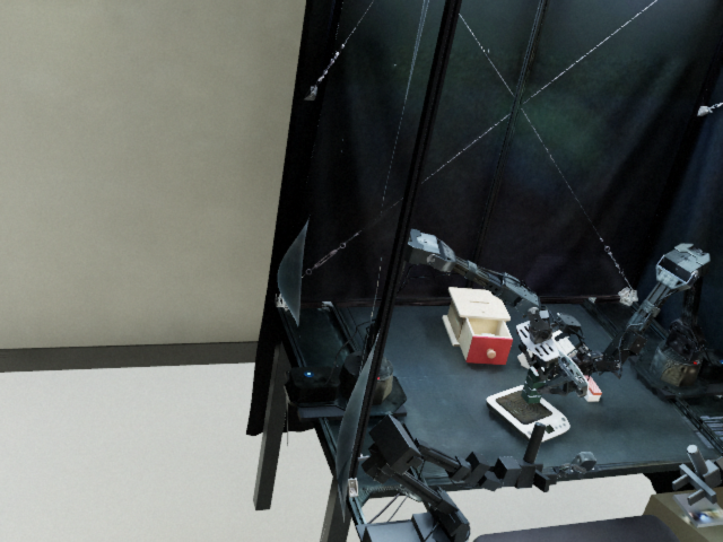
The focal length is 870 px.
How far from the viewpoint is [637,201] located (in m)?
2.702

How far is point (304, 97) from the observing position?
2.202m

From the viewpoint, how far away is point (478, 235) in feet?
8.450

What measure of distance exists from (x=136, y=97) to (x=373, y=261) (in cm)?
99.3

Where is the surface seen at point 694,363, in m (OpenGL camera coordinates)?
(0.920, -0.255, -2.397)

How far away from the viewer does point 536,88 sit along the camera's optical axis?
2387mm

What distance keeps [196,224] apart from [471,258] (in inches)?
42.20

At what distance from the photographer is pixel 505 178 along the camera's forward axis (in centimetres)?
251.2

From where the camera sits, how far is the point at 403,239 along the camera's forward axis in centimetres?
158.1

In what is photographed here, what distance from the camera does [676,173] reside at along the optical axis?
2.657 m

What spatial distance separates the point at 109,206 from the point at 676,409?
194.4 cm

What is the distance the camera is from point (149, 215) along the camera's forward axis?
3.065m

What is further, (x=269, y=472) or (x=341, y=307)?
(x=269, y=472)

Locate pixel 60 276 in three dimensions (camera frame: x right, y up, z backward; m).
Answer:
(-1.072, -0.018, -3.084)

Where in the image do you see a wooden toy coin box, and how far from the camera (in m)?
[477, 313], 2.432 m

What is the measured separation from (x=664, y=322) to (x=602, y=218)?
1.330 ft

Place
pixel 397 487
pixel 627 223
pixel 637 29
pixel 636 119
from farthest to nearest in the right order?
1. pixel 627 223
2. pixel 636 119
3. pixel 637 29
4. pixel 397 487

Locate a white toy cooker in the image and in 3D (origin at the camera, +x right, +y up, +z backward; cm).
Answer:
(524, 424), at (40.4, -37.9, -214.6)

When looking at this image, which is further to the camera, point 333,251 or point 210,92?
point 210,92
